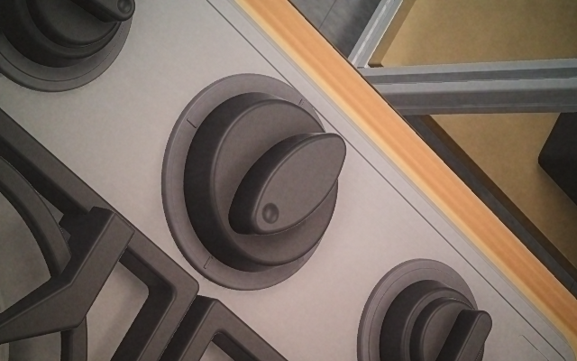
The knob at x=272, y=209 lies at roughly 18.9 inches from the camera.
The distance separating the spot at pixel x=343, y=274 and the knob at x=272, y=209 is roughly 2.0 inches.
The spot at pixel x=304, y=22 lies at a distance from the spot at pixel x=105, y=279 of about 4.5 inches.
